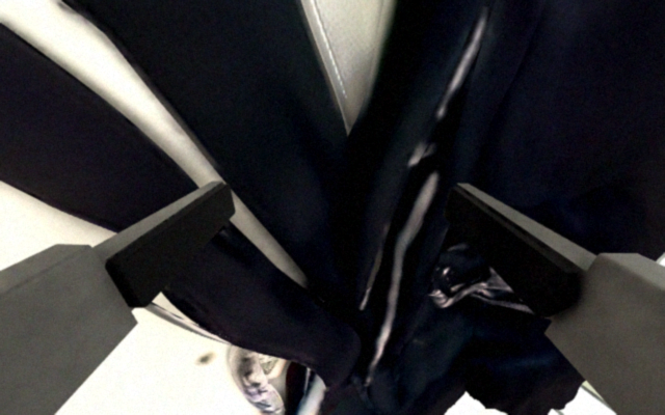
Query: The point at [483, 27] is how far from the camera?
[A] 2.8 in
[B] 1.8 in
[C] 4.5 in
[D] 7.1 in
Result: [C]
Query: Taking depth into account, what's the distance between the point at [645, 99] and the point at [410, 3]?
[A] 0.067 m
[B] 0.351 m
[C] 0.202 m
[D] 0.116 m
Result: [C]
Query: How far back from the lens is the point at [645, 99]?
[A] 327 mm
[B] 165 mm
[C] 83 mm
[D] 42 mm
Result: [B]
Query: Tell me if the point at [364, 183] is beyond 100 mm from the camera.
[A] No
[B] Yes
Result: [B]
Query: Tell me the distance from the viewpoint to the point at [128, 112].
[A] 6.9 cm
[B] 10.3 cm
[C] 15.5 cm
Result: [B]
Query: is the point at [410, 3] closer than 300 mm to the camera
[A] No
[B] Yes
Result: [B]
